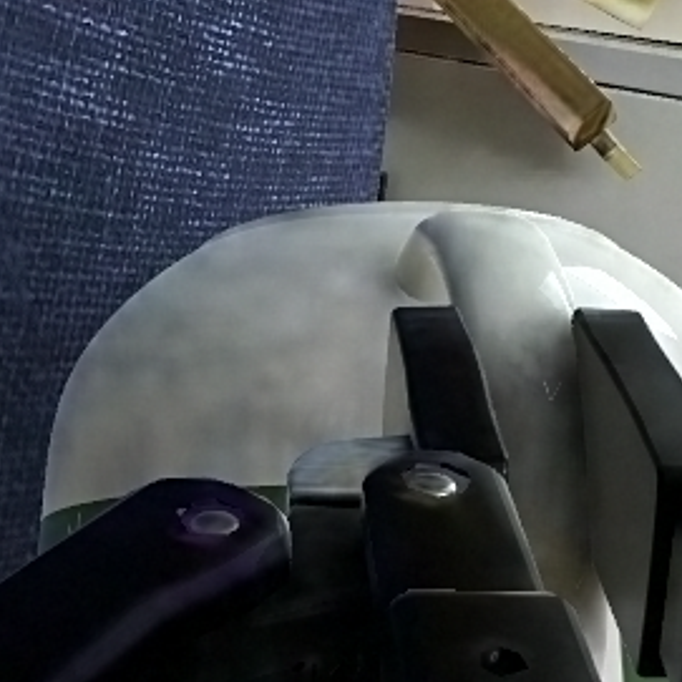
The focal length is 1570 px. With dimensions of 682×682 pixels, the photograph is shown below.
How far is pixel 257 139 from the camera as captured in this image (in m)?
0.380

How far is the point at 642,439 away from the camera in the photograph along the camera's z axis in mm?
145

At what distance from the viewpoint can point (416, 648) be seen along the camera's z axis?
101 millimetres

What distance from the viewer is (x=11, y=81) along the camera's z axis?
29.4 centimetres

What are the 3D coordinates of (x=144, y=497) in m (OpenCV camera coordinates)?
(-0.016, 0.012, 0.125)

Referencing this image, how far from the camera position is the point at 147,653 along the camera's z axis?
11.2cm

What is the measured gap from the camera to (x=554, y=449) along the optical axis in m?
0.165

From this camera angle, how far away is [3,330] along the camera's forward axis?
311 millimetres

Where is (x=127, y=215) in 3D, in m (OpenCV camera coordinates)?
(-0.047, -0.027, 0.339)

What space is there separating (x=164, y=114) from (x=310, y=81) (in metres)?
0.065

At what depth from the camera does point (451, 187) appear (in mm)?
1073
